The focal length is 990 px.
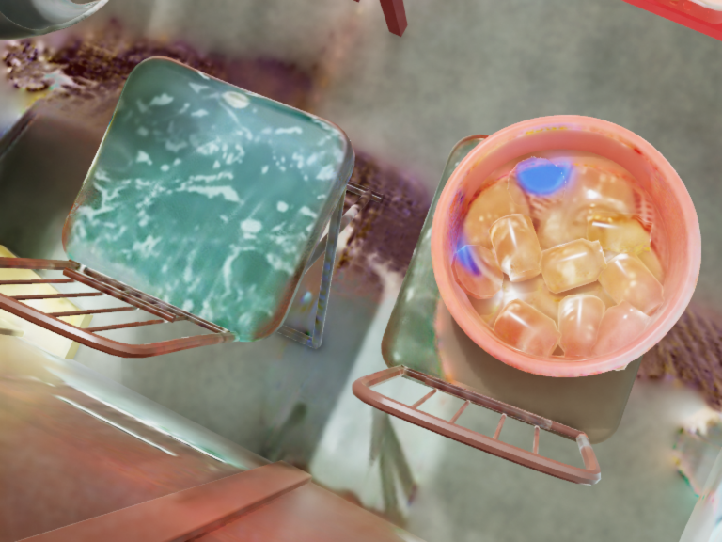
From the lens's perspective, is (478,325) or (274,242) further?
(274,242)

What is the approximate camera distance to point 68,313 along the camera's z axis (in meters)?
1.165

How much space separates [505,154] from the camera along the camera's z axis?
1.372m

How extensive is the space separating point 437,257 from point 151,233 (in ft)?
1.501

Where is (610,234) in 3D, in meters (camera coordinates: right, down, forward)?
(0.340, -0.049, 1.348)

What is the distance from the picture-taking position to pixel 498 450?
39.80 inches

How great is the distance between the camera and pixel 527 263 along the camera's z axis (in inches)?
52.49

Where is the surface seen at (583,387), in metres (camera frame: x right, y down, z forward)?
(0.313, 0.163, 1.395)

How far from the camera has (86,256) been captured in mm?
1517

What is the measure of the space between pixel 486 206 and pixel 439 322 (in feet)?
0.597

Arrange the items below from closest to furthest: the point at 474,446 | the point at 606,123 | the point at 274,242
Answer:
the point at 474,446 → the point at 606,123 → the point at 274,242

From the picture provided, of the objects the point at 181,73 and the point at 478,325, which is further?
the point at 181,73

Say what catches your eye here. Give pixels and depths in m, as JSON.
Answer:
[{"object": "filled basin", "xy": [593, 230], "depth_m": 1.354}, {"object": "chair", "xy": [237, 250], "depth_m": 1.485}]

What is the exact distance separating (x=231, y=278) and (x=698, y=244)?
2.175 feet

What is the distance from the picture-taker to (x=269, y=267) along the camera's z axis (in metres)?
1.477

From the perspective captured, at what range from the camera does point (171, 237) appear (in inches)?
59.07

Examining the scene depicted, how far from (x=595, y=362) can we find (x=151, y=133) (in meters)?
0.746

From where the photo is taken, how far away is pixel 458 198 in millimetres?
1354
